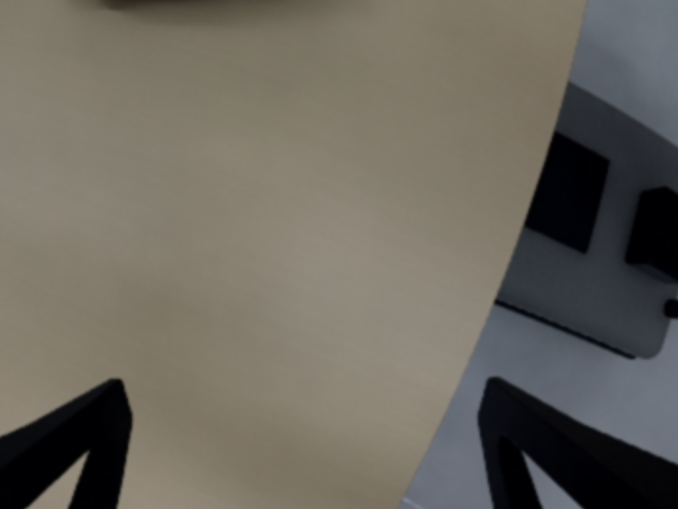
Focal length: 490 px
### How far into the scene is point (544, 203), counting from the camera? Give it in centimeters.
84.5 cm

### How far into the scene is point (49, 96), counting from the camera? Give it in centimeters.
27.0 cm

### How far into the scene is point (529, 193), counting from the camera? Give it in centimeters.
28.6 cm

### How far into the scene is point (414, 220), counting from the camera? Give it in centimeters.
28.1 cm

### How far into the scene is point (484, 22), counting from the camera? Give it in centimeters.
28.8 cm

